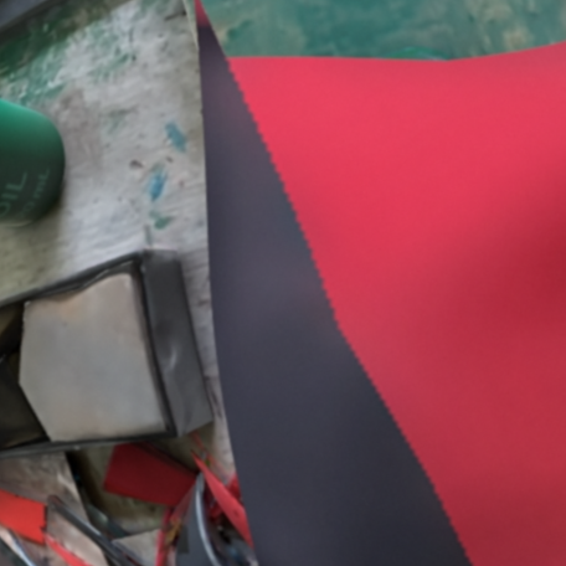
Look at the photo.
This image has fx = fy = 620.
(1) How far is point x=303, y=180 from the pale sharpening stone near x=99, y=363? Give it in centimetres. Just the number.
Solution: 14.4
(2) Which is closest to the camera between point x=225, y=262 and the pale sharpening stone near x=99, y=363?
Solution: point x=225, y=262
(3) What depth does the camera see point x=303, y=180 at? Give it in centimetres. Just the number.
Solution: 10.2
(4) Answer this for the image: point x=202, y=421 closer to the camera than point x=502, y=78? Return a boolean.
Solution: false
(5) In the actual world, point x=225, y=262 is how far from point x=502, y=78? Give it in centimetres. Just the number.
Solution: 5.6
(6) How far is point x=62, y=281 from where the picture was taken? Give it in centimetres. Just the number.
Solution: 22.3
